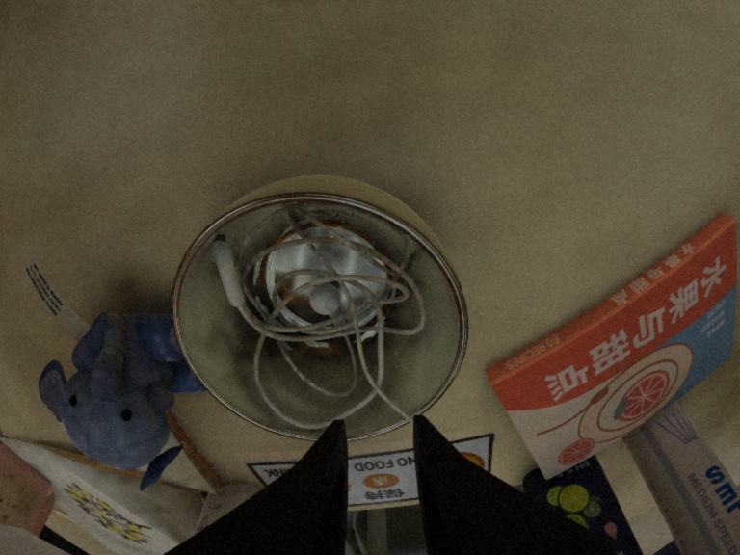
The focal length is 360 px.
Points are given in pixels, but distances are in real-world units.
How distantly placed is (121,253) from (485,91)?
215 millimetres

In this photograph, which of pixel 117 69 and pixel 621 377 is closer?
pixel 117 69

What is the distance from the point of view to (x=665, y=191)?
0.161 meters

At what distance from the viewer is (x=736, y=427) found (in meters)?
0.298

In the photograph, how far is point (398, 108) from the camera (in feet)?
0.486

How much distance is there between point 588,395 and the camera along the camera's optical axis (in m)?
0.209

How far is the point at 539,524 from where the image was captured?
4.1 cm

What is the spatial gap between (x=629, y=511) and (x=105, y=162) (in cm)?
71.8

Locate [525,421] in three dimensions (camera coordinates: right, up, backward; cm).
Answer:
(10.7, -9.9, -21.7)

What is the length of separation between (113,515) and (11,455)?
0.646 ft

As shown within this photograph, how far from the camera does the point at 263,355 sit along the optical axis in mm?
170

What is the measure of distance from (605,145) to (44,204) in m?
0.335

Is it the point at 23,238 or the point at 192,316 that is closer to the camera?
the point at 192,316

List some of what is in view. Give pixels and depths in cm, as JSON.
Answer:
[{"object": "white wired earphones", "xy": [231, 277], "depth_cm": 12.7}, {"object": "blue plush toy", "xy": [98, 418], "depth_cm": 13.1}]

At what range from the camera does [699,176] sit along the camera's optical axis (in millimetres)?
155

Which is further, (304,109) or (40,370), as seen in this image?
(40,370)

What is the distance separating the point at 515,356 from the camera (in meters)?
0.206

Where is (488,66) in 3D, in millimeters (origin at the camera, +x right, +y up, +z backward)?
(54, 96, -138)
